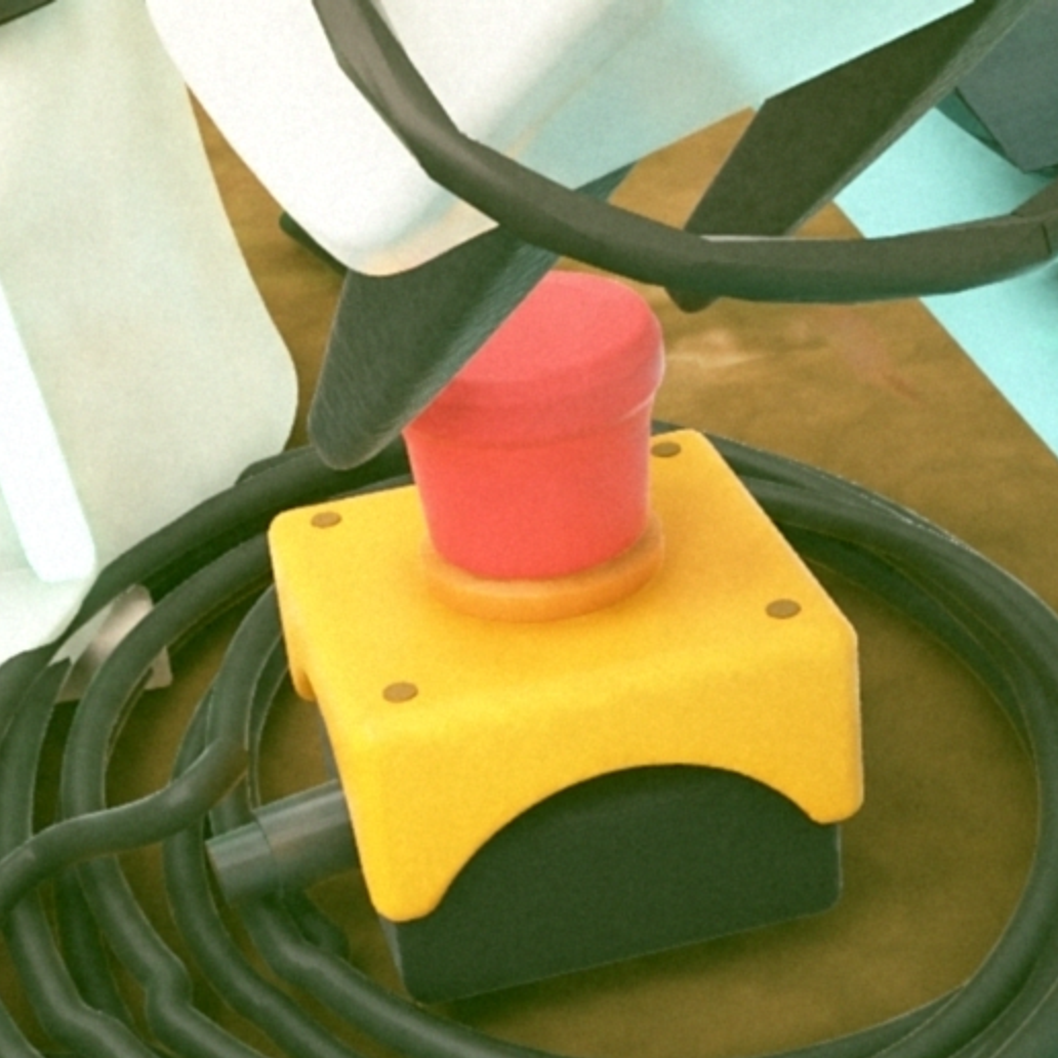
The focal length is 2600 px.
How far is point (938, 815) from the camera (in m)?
0.428
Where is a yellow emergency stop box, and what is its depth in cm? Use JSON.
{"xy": [614, 683], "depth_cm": 36.6}
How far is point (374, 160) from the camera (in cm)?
22.4
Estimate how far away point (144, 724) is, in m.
0.464
